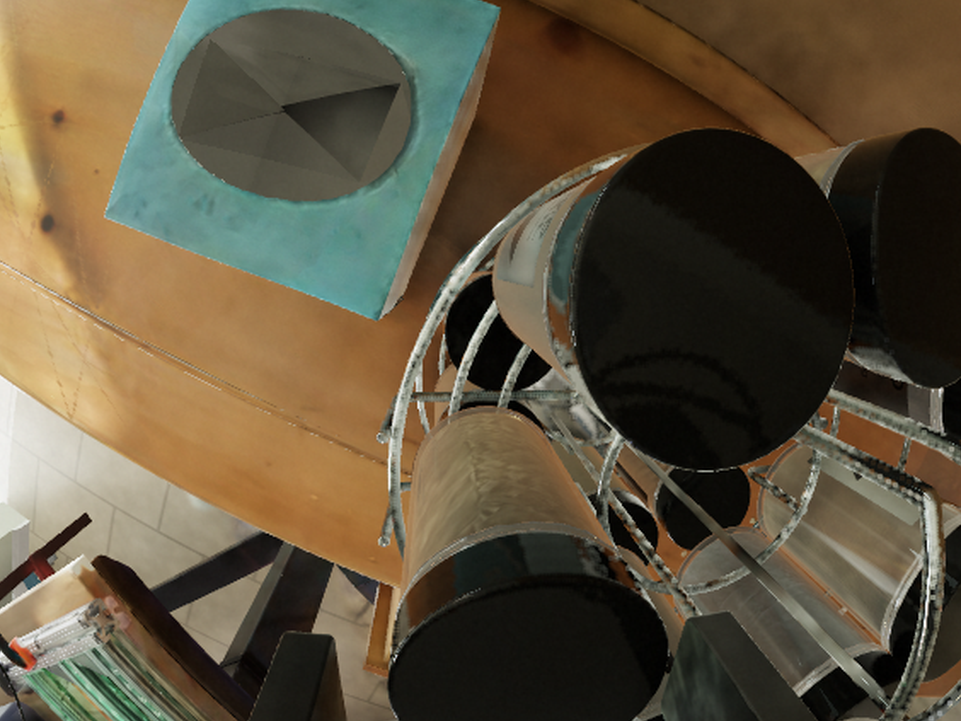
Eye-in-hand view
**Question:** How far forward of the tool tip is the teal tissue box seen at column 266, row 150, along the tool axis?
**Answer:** around 10.1 cm

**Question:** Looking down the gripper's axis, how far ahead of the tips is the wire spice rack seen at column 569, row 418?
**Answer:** around 22.3 cm

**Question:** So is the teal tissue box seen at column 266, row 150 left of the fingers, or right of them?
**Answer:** left

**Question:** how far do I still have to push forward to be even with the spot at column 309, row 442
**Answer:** around 23.2 cm

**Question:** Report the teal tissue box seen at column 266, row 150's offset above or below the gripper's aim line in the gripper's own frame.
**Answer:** 9.9 cm up

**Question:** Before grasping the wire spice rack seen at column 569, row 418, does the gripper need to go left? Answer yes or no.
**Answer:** no

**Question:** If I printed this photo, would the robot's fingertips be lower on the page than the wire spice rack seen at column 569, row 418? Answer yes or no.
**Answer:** yes

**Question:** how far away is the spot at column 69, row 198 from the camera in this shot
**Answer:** around 27.7 cm

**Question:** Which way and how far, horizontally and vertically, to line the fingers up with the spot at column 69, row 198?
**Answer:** 25.8 cm to the left and 11.8 cm up

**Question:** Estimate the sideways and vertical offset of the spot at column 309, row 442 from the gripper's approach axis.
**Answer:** 8.8 cm to the left and 4.3 cm down

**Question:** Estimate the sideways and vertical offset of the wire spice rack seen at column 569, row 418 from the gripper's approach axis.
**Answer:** 6.6 cm to the right and 2.5 cm down

